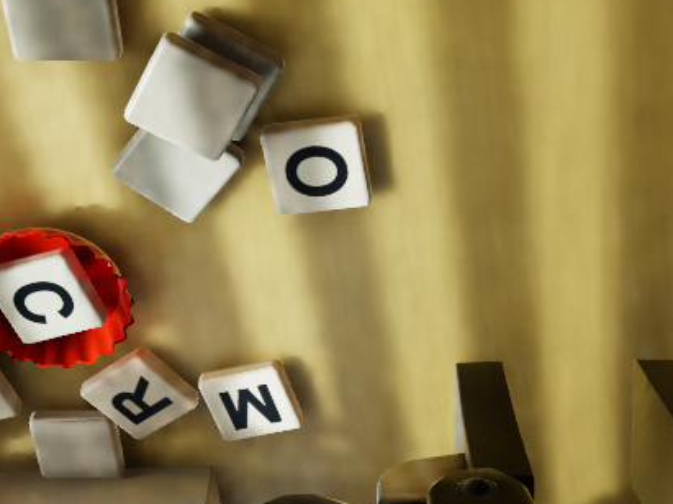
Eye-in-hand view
The TCP must translate sideways to align with the small tile seen at column 252, row 390, by 5.7 cm left.
Measured left/right from the fingertips, pixel column 4, row 360 sits 11.1 cm left.
Ignoring sideways offset, the small tile seen at column 252, row 390 is ahead of the fingertips along the gripper's axis by 6.6 cm.
The approach depth from the fingertips to pixel column 4, row 360 is about 6.9 cm.
